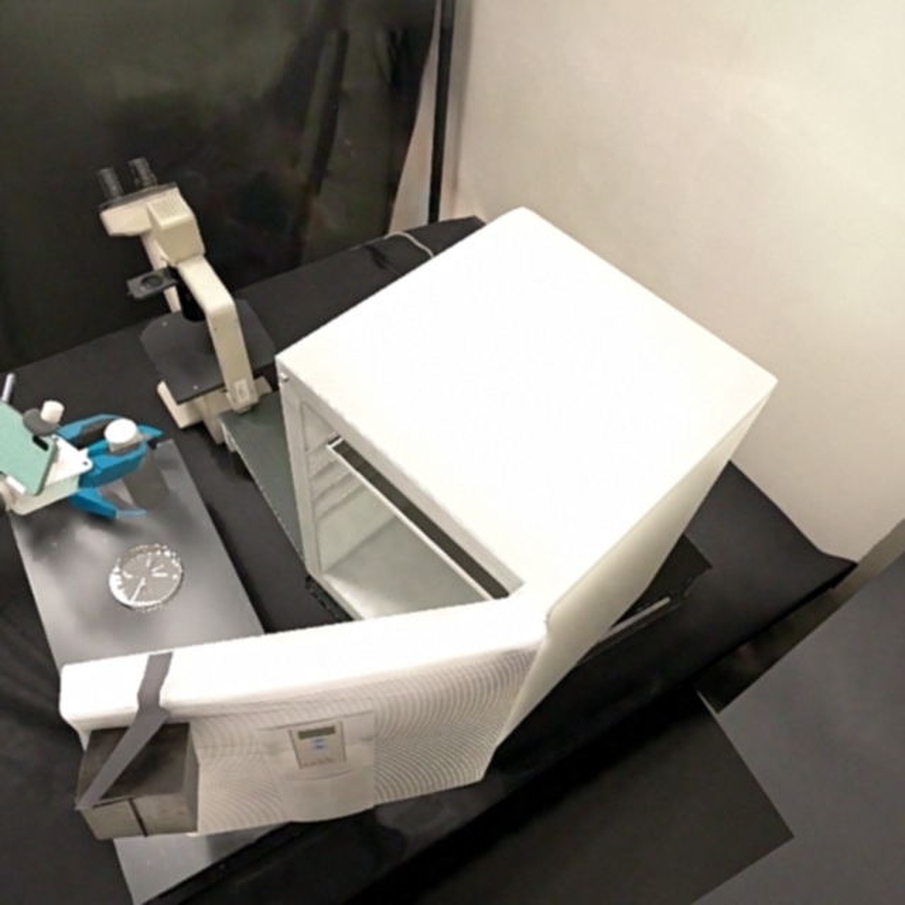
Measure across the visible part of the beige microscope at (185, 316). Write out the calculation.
Physical size ≈ 45.9 cm
Edges: (98, 171), (242, 411)
Apparent size = √((242 − 98)² + (411 − 171)²) = 280 px
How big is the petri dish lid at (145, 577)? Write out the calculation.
Physical size ≈ 9.4 cm
Edges: (120, 603), (172, 551)
Apparent size = √((172 − 120)² + (603 − 551)²) = 74 px
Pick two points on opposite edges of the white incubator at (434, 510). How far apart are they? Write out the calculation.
Physical size ≈ 70.8 cm
Edges: (215, 832), (605, 261)
Apparent size = √((605 − 215)² + (832 − 261)²) = 691 px
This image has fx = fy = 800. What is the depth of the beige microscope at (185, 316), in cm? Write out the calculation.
Distance = focal length × physical size ÷ apparent size = 800 × 45.9 ÷ 280 = 131.1 cm
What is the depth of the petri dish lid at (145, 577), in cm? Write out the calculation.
Distance = focal length × physical size ÷ apparent size = 800 × 9.4 ÷ 74 = 101.6 cm
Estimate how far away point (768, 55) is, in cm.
109.7
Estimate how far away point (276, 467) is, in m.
1.227
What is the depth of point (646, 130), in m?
1.335
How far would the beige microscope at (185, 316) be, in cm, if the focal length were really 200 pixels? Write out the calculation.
Distance = focal length × physical size ÷ apparent size = 200 × 45.9 ÷ 280 = 32.8 cm
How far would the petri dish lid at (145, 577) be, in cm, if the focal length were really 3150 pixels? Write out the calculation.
Distance = focal length × physical size ÷ apparent size = 3150 × 9.4 ÷ 74 = 400.1 cm
